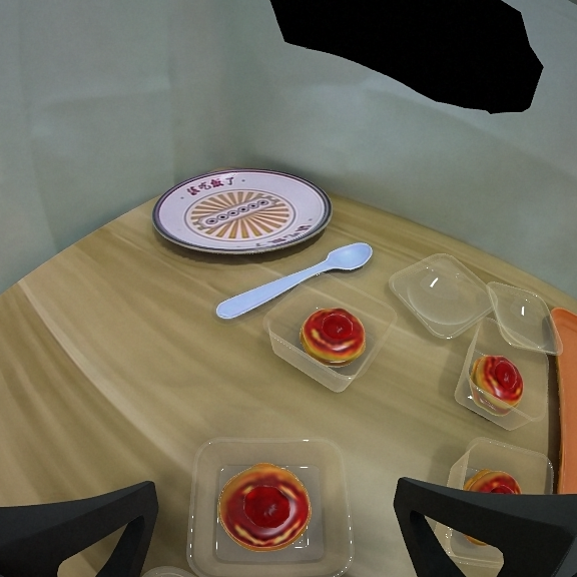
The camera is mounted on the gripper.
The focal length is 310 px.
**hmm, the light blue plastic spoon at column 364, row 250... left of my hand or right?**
right

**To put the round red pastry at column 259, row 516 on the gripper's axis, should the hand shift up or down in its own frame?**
down

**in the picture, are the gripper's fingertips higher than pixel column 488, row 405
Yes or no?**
no

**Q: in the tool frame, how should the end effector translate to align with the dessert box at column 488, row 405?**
13.4 cm right; 0.5 cm up

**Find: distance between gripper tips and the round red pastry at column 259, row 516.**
2.8 cm

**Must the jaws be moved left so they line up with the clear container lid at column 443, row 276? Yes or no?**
no

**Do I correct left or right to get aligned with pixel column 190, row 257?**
left

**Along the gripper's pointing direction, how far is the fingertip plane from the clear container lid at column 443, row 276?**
14.8 cm

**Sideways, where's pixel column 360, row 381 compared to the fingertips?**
5.6 cm right

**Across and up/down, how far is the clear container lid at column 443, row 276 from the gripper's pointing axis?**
15.3 cm right; 8.9 cm up

